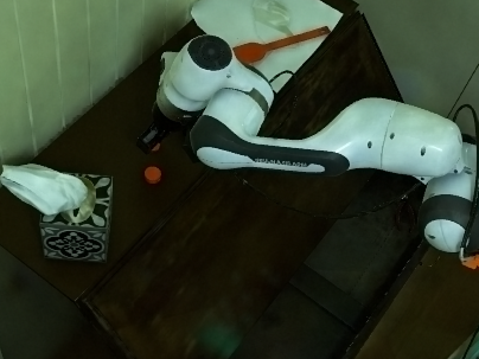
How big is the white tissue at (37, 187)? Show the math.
Real size ≈ 14.7 cm
Edge pixels: (0, 176), (81, 202)
Size in the image = √((81 − 0)² + (202 − 176)²) = 85 px
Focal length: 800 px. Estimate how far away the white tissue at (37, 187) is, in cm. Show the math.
Depth = focal length × real size / size in the image = 800 × 14.7 / 85 = 138.4 cm
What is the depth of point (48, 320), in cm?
159.7
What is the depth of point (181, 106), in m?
1.356
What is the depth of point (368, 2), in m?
2.520
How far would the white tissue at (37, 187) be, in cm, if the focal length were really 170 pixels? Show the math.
Depth = focal length × real size / size in the image = 170 × 14.7 / 85 = 29.4 cm
